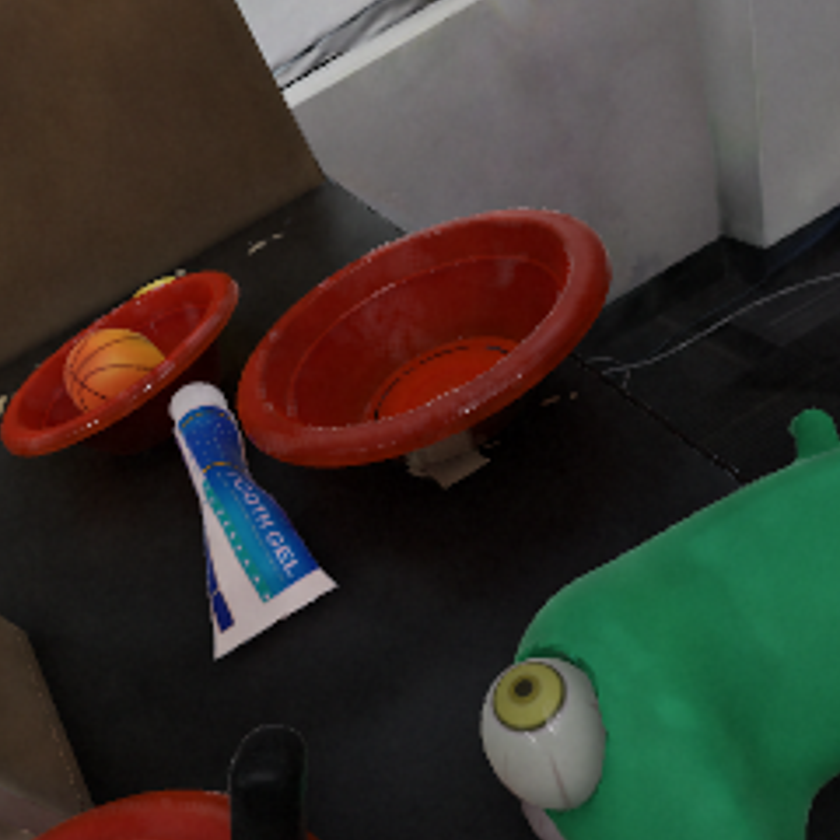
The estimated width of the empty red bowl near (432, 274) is 16.0 centimetres.
